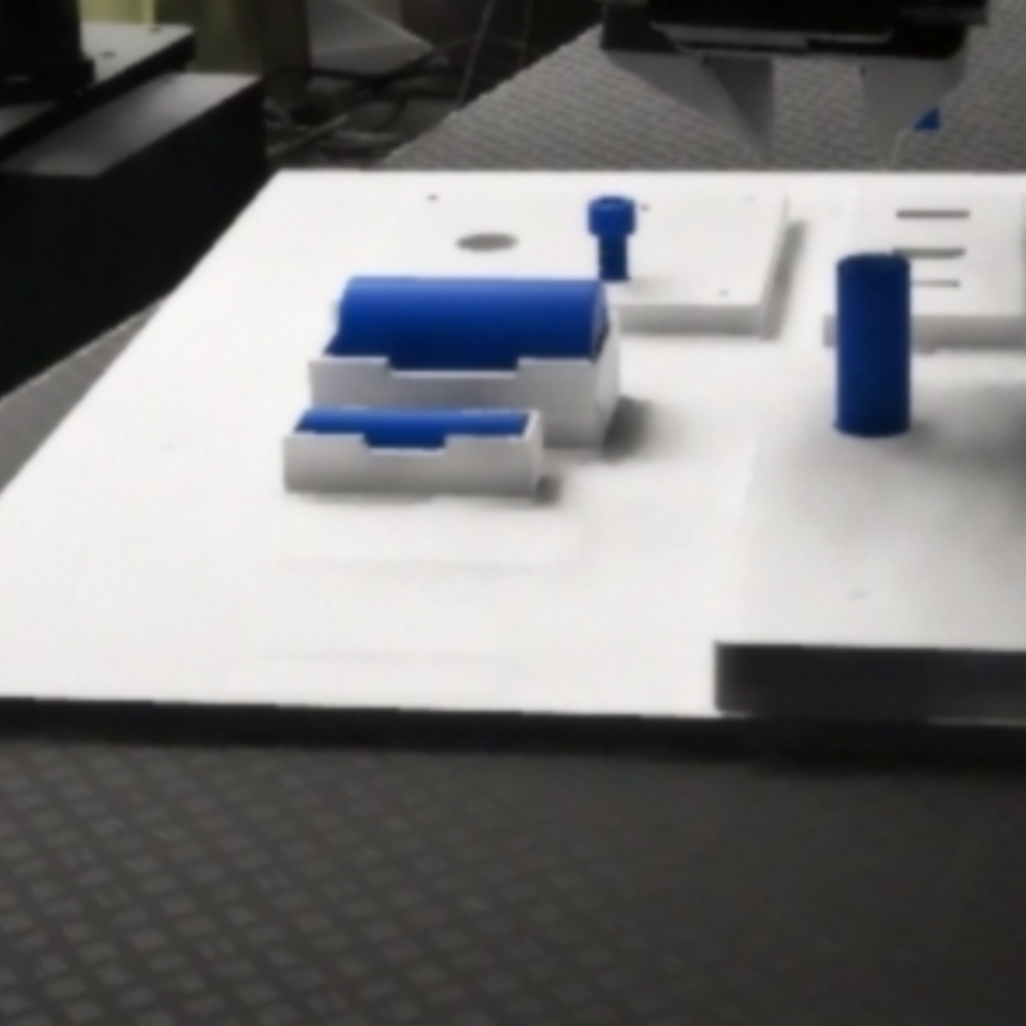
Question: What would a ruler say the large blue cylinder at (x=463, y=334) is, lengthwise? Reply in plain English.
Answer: Probably 6.1 cm.

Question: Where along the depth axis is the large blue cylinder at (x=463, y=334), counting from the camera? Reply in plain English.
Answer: I'd estimate 71.3 cm.

